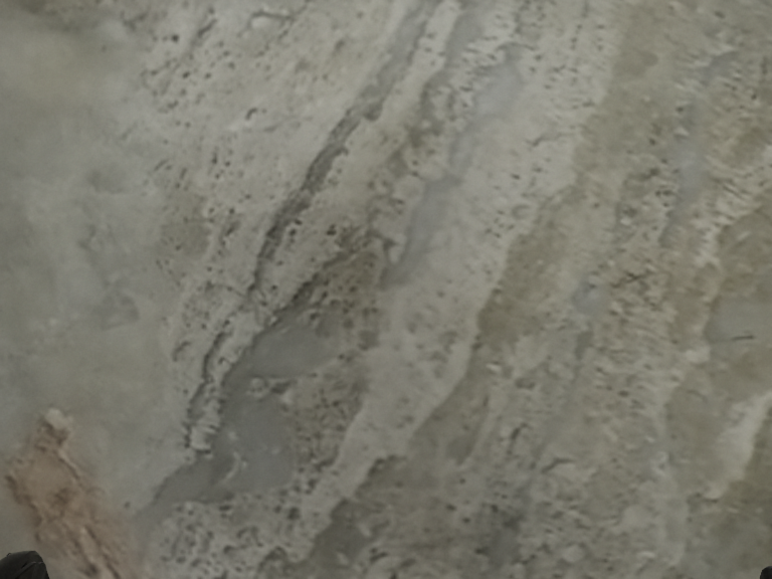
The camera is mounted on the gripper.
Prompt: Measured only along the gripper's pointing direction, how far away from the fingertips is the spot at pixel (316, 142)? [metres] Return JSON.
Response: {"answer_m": 0.135}

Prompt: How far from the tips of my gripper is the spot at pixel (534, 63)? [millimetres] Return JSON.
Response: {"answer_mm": 149}

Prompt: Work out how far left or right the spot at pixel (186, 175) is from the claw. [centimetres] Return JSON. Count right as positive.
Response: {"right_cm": -5.5}

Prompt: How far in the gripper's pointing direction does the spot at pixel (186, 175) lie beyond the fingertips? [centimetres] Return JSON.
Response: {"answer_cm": 13.1}

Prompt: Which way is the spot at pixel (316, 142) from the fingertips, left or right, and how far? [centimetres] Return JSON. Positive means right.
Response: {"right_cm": -2.2}

